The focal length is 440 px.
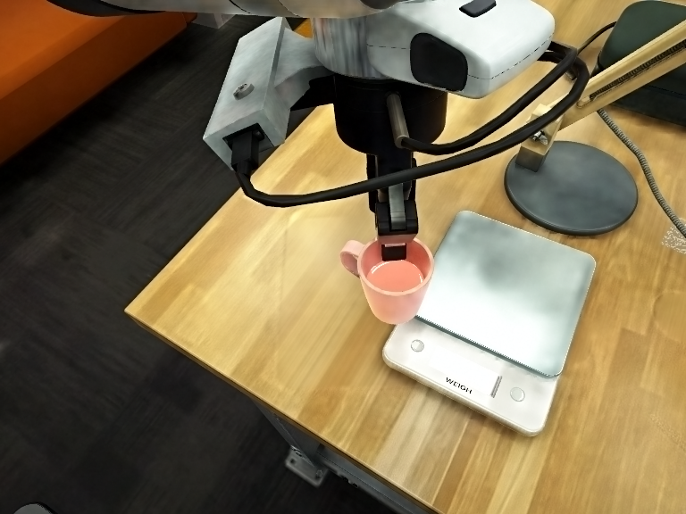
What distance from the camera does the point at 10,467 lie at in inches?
43.06

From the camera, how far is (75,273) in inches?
55.66

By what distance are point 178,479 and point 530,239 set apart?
0.994 metres

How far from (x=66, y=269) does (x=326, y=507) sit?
1.094 m

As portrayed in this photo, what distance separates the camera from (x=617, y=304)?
44.4 cm

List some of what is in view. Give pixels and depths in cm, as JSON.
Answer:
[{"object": "pink cup", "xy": [387, 299], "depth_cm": 35.6}, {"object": "desk lamp", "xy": [609, 197], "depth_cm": 50.7}]

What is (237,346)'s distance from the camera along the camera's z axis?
44.9 centimetres

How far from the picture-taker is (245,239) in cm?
52.6

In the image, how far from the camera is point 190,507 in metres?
1.015

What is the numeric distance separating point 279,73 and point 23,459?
1.296 m

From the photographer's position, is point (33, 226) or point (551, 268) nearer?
point (551, 268)

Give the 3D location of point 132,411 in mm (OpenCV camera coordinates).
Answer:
(-548, 403, 1149)

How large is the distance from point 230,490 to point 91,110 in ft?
5.495

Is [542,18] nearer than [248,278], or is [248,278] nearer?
[542,18]

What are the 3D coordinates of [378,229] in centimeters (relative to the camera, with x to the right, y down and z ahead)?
(2.3, -1.8, 29.2)

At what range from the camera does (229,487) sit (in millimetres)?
1032

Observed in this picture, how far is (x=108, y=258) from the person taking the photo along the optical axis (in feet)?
4.719

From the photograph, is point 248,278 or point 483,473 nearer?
point 483,473
